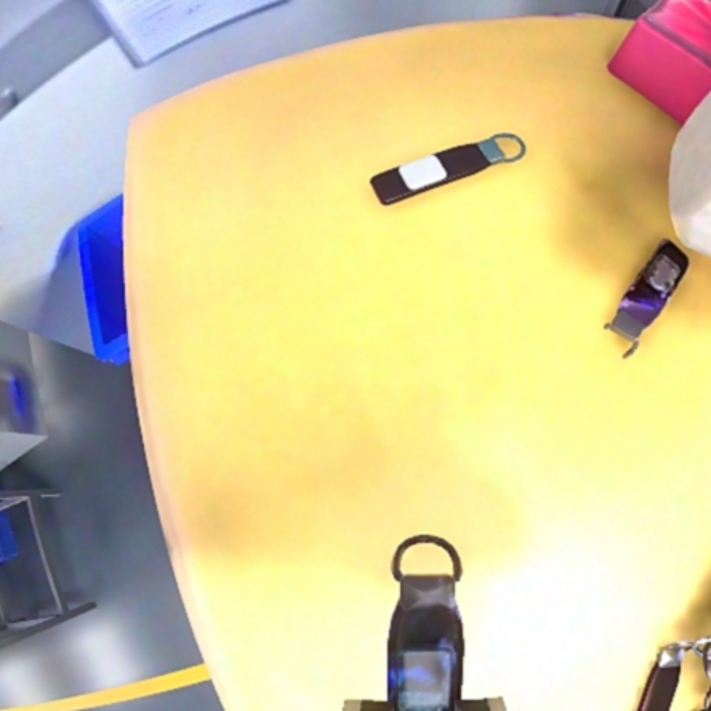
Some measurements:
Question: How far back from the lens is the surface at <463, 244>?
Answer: approx. 21.9 cm

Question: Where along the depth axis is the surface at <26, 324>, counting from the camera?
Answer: approx. 90.1 cm

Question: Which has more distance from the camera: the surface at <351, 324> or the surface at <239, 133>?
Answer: the surface at <239, 133>

